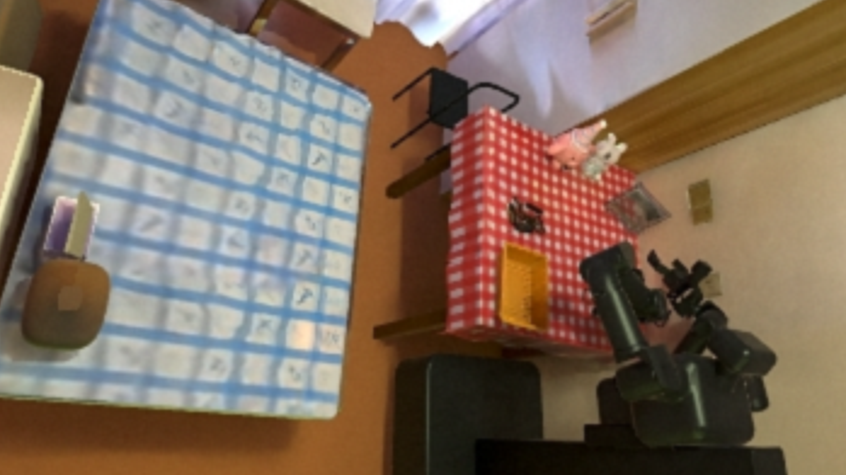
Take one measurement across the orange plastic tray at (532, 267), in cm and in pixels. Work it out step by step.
Real span ≈ 25.5 cm
Opposite edges: (522, 247), (522, 327)
Span in the image = 327 - 247 = 80 px
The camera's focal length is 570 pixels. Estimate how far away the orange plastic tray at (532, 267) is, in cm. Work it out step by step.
Distance from the camera = focal length × real span / span in the image = 570 × 25.5 / 80 = 181.7 cm
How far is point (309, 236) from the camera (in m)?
1.722
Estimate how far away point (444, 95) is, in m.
2.446
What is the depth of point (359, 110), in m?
1.957
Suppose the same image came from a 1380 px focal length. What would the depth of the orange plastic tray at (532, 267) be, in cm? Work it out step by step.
Distance from the camera = focal length × real span / span in the image = 1380 × 25.5 / 80 = 439.9 cm
